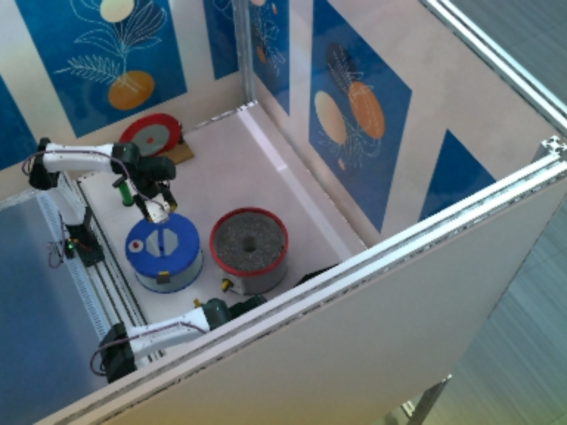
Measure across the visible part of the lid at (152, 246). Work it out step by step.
Real span: about 21.9 cm
Edge pixels: (125, 251), (197, 238)
Span in pixels = sqrt((197 - 125)^2 + (251 - 238)^2) = 73 px
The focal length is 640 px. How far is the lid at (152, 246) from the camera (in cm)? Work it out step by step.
Depth = focal length * real span / span in pixels = 640 * 21.9 / 73 = 192.0 cm
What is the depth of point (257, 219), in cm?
197.7
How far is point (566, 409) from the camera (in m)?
2.513
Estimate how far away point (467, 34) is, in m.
1.195
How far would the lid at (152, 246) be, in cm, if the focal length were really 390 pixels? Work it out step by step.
Depth = focal length * real span / span in pixels = 390 * 21.9 / 73 = 117.0 cm
